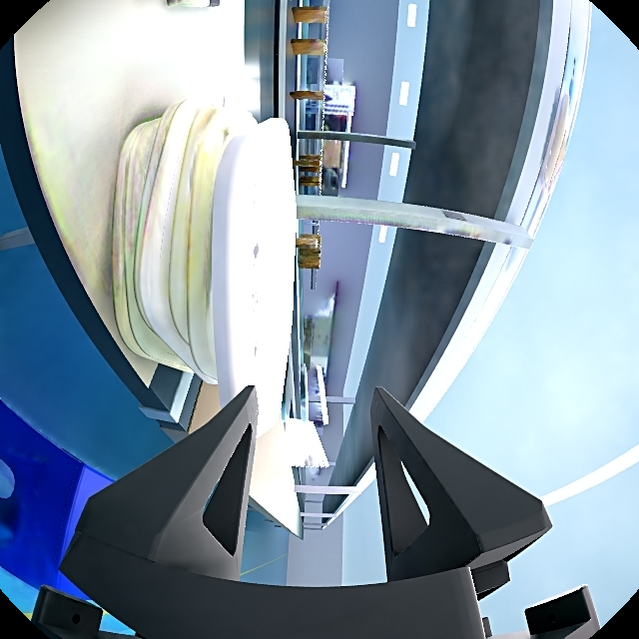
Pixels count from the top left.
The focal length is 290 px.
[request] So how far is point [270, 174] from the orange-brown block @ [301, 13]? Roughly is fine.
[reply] The distance of point [270, 174] from the orange-brown block @ [301, 13] is about 101 centimetres.
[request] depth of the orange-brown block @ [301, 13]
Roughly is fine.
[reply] From where the picture was taken, the orange-brown block @ [301, 13] is about 56 centimetres away.
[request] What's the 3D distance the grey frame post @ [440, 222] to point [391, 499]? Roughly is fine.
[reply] Taking depth into account, the grey frame post @ [440, 222] and point [391, 499] are 43 centimetres apart.
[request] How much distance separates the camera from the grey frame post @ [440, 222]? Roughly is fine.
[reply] The camera is separated from the grey frame post @ [440, 222] by 41 centimetres.
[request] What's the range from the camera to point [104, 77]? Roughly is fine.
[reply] In this image, the depth of point [104, 77] is roughly 9 centimetres.
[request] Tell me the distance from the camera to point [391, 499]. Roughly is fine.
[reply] The distance between the camera and point [391, 499] comes out to 8 centimetres.
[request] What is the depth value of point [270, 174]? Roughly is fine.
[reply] The picture puts point [270, 174] at a depth of 15 centimetres.
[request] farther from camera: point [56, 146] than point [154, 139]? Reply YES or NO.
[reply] NO.
